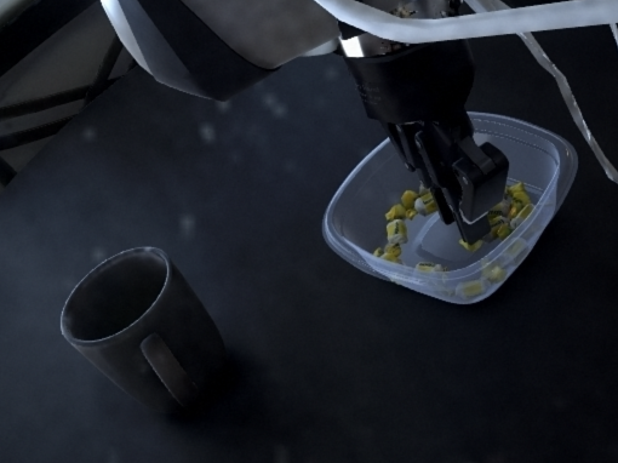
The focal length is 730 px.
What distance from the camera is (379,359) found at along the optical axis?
0.529 meters

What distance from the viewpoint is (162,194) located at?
2.645ft

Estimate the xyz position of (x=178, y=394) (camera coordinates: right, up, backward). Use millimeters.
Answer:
(-88, -110, -492)

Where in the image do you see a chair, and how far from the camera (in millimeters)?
(1, 59), 1070 millimeters

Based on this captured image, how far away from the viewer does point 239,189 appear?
75.5cm

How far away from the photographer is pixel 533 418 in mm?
449

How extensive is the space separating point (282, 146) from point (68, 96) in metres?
0.520

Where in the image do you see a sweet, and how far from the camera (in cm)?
[394, 215], 61.2 cm

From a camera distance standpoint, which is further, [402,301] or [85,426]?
[85,426]

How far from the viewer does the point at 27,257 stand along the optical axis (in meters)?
0.823

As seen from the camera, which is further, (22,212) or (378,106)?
(22,212)

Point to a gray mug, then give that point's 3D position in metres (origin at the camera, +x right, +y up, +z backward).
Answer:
[150,314], at (-0.107, -0.056, -0.496)

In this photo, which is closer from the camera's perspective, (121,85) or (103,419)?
(103,419)

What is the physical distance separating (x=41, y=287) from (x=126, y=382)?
0.944ft

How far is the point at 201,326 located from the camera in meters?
0.541

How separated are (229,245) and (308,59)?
308 millimetres

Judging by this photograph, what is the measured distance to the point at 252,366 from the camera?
0.573 meters

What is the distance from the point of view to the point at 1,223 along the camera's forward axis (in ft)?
2.961

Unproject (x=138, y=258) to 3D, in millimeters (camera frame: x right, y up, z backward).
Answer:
(-129, -21, -560)

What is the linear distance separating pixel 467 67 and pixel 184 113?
21.44 inches
